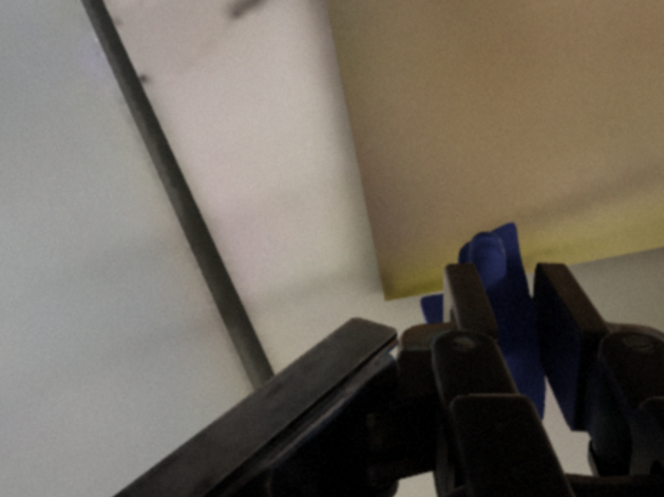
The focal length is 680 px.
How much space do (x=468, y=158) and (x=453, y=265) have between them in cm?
12.1

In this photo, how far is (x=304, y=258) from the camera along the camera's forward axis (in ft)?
0.998

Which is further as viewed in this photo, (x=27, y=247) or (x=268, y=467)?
(x=27, y=247)

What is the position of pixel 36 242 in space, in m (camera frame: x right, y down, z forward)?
(-0.134, -0.003, 0.305)

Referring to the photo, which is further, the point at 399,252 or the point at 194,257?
the point at 194,257

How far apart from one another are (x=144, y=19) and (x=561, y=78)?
169 millimetres

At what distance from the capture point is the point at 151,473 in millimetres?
88

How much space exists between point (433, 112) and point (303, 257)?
86mm

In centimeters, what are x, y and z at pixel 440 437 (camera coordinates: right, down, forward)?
(1.8, 3.1, 11.3)

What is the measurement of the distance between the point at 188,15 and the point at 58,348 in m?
0.167

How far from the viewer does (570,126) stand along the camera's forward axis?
26.7 centimetres

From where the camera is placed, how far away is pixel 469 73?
26.2 cm

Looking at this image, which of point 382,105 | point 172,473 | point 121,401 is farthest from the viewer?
point 121,401

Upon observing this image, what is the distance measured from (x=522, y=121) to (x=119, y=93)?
16.7 centimetres

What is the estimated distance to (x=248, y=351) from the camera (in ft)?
1.105

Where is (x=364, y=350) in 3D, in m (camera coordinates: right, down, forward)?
(0.005, 0.017, 0.114)

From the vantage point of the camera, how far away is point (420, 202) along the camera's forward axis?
27.8 cm

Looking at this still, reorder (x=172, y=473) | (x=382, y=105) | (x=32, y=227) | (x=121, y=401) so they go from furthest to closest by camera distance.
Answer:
(x=121, y=401), (x=32, y=227), (x=382, y=105), (x=172, y=473)

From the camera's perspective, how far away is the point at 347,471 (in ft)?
0.395

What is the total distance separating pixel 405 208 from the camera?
27.9 centimetres

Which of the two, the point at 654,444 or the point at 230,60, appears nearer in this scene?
the point at 654,444

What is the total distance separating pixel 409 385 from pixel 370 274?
0.609 feet

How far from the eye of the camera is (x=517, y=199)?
0.906 ft
